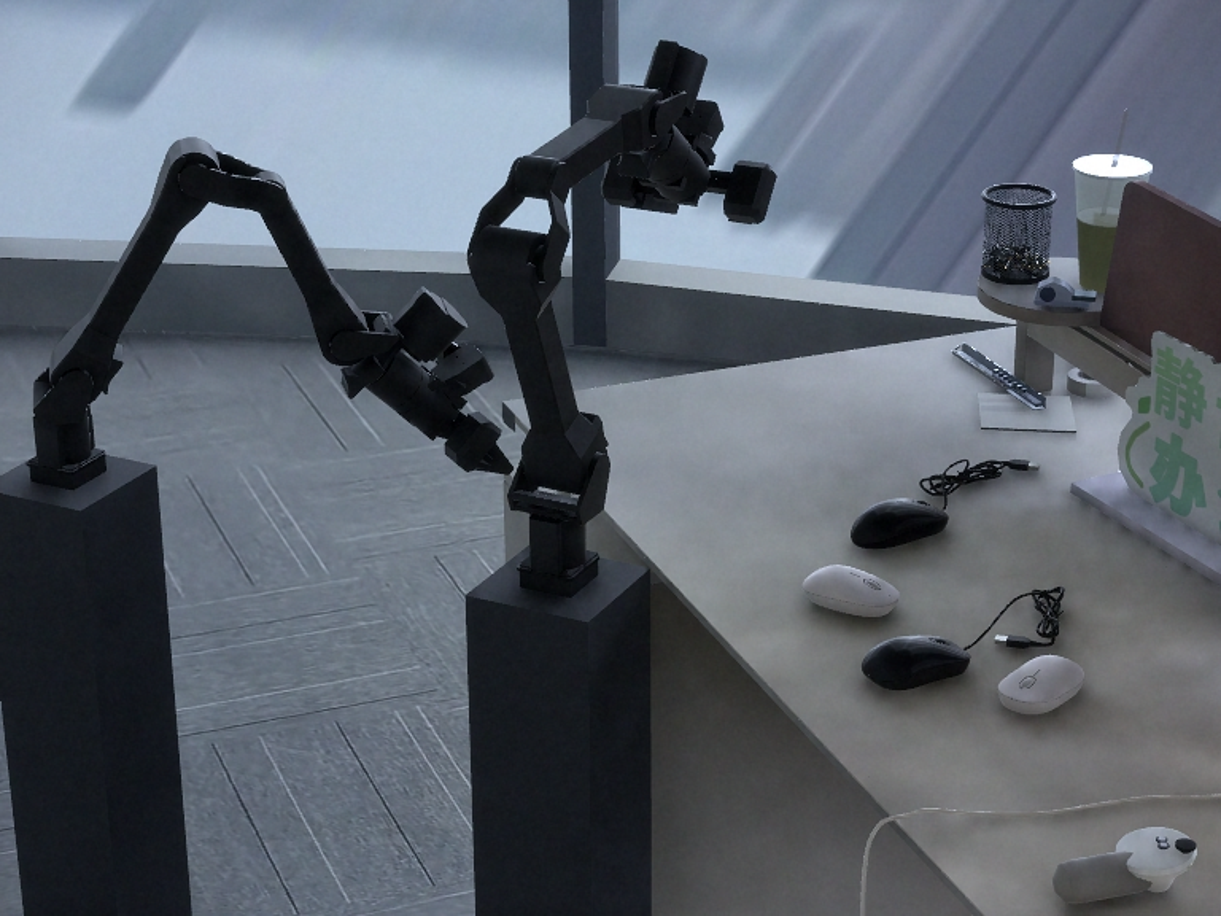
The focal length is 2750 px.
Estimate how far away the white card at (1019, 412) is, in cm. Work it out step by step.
True span: about 10.8 cm
Edge pixels: (979, 411), (1073, 415)
Apparent span = sqrt((1073 - 979)^2 + (415 - 411)^2) = 94 px
Depth = focal length * true span / apparent span = 2750 * 10.8 / 94 = 316.0 cm
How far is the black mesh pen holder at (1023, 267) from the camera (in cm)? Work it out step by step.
True span: about 7.4 cm
Edge pixels: (985, 233), (1050, 233)
Apparent span = 1050 - 985 = 65 px
Depth = focal length * true span / apparent span = 2750 * 7.4 / 65 = 313.1 cm
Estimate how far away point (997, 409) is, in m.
3.217
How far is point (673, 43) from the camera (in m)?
2.812
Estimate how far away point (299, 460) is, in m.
5.021
